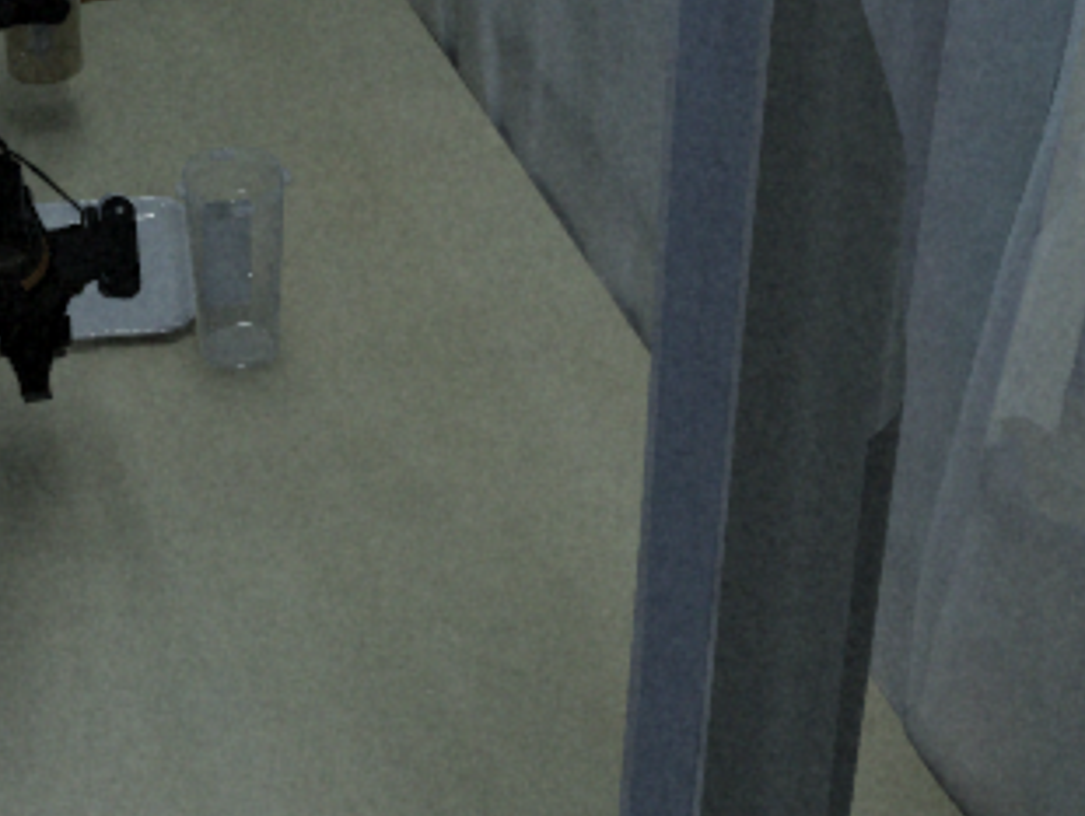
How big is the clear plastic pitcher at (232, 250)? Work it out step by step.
True span ~ 18.0 cm
Endpoints: (232, 147), (232, 370)
Span in pixels = 370 - 147 = 223 px
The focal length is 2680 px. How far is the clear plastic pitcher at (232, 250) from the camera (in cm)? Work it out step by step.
Depth = focal length * true span / span in pixels = 2680 * 18.0 / 223 = 216.3 cm
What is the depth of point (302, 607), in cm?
192.1
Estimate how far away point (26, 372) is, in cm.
193.4
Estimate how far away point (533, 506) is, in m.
2.023
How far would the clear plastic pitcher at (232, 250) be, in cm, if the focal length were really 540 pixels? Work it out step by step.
Depth = focal length * true span / span in pixels = 540 * 18.0 / 223 = 43.6 cm
